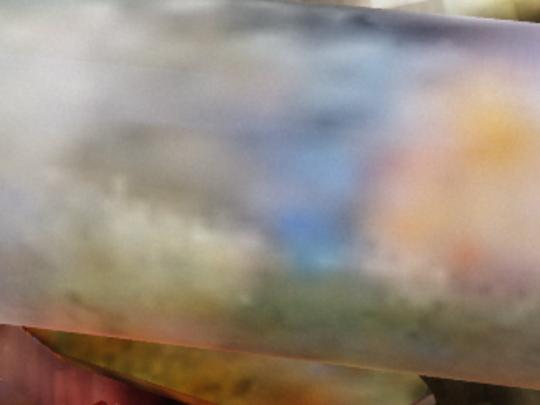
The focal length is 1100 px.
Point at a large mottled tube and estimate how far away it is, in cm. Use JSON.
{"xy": [509, 227], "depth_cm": 31.6}
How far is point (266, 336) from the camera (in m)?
0.350
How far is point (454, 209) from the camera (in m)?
0.317
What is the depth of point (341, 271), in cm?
32.7
